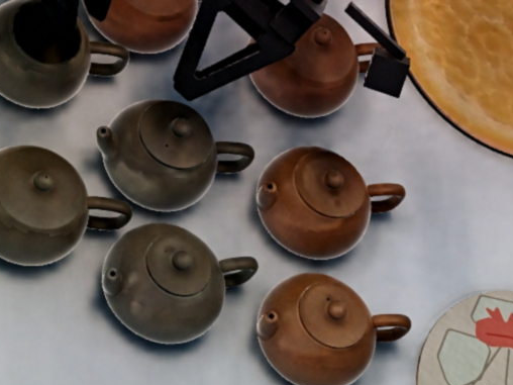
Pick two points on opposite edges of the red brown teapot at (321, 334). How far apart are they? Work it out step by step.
True size ≈ 8.1 cm
Endpoints: (262, 303), (370, 360)
Apparent size = √((370 - 262)² + (360 - 303)²) = 122 px
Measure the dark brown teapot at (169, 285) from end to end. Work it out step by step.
True size ≈ 8.2 cm
Endpoints: (105, 258), (221, 307)
Apparent size = √((221 - 105)² + (307 - 258)²) = 126 px
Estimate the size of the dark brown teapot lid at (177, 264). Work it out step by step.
True size ≈ 4.5 cm
Endpoints: (153, 240), (202, 289)
Apparent size = √((202 - 153)² + (289 - 240)²) = 69 px
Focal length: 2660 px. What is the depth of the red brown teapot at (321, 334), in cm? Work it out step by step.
Distance = focal length · true size / apparent size = 2660 · 8.1 / 122 = 176.6 cm
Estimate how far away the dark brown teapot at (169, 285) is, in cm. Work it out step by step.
Distance = focal length · true size / apparent size = 2660 · 8.2 / 126 = 173.1 cm
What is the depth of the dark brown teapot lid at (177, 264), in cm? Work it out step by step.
Distance = focal length · true size / apparent size = 2660 · 4.5 / 69 = 173.5 cm
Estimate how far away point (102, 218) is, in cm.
173.6
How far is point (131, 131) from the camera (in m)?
1.74
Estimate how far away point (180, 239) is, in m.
1.71
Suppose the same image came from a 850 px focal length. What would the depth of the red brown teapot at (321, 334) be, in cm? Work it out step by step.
Distance = focal length · true size / apparent size = 850 · 8.1 / 122 = 56.4 cm
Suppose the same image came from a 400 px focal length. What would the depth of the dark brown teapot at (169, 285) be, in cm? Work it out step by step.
Distance = focal length · true size / apparent size = 400 · 8.2 / 126 = 26.0 cm
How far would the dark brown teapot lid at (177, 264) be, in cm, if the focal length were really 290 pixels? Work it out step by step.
Distance = focal length · true size / apparent size = 290 · 4.5 / 69 = 18.9 cm
